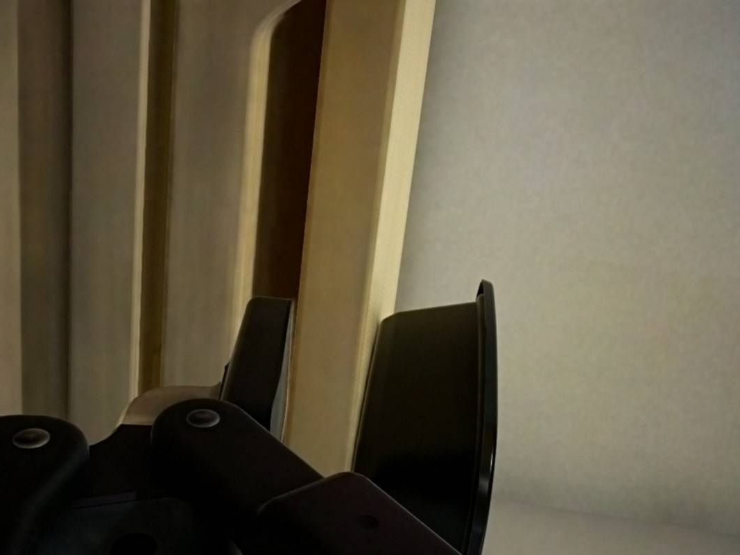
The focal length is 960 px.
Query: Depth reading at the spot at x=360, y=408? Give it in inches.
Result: 13.3
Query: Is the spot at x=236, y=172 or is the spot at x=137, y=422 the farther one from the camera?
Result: spot at x=236, y=172
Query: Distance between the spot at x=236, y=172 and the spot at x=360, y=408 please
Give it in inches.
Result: 4.6
